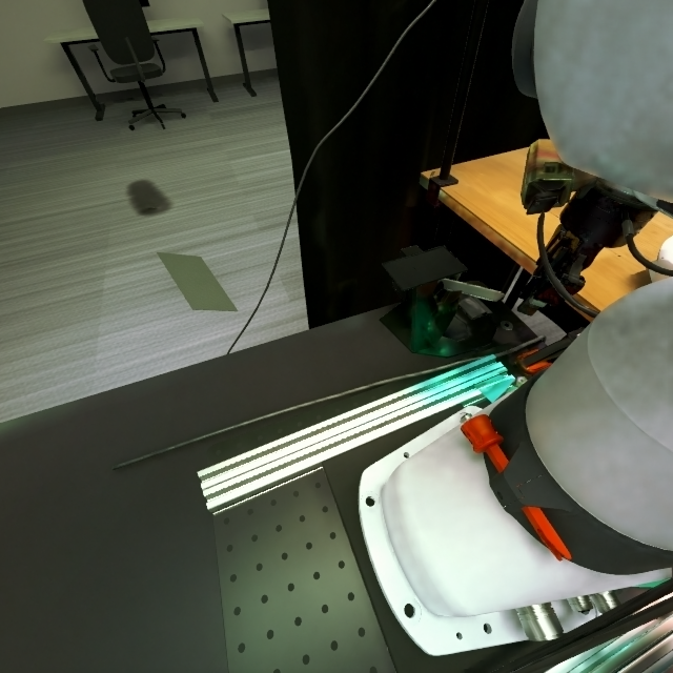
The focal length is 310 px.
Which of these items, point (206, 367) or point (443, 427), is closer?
point (443, 427)

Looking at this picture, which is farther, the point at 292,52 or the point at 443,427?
the point at 292,52

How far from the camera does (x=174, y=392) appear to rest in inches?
17.50

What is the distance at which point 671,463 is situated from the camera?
4.66 inches

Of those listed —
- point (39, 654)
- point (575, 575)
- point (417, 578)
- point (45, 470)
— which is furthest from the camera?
point (45, 470)

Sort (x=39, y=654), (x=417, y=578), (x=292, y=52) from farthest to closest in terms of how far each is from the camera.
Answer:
1. (x=292, y=52)
2. (x=39, y=654)
3. (x=417, y=578)

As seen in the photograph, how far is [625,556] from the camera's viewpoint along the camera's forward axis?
160mm

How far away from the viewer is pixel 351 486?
0.323 metres

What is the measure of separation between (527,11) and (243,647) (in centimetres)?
56.5

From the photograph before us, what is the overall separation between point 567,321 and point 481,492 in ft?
5.430

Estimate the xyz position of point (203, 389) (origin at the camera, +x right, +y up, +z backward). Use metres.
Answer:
(-0.190, -0.076, -0.446)

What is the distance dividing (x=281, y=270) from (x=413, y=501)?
1800 mm

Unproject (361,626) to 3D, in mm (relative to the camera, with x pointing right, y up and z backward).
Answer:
(22, -256, -276)

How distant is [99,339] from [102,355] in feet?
0.420

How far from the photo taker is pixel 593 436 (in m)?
0.144

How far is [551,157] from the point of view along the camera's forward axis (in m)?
0.328

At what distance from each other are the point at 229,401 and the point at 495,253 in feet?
3.990

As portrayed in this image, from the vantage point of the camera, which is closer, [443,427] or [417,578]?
[417,578]

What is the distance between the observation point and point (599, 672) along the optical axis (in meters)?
0.239

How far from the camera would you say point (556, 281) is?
246 mm

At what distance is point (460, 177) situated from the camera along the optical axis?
77.5 centimetres

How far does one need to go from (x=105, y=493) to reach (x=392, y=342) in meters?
0.415

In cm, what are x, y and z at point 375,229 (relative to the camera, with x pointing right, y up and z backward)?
(11.7, 31.6, -92.5)
